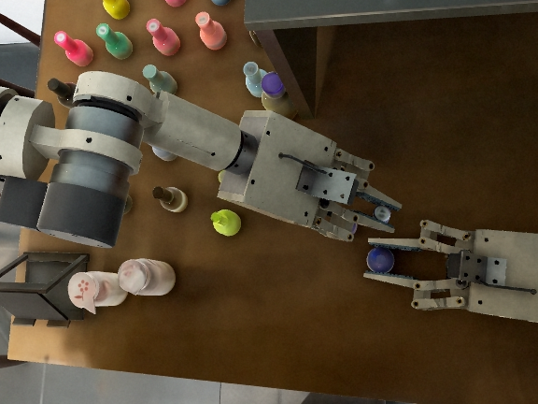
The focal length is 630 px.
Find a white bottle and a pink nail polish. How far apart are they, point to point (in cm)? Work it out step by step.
White bottle: at (162, 282), depth: about 73.7 cm
Pink nail polish: at (164, 47), depth: about 81.7 cm
Difference in the image plane: about 29.2 cm
Depth difference = 81.7 - 73.7 = 8.0 cm
Total distance = sqrt(difference in the image plane^2 + depth difference^2) = sqrt(29.2^2 + 8.0^2) = 30.3 cm
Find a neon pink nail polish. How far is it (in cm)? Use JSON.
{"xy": [81, 53], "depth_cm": 85.1}
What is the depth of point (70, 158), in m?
0.44
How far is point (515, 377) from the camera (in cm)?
66.3
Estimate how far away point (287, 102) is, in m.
0.72
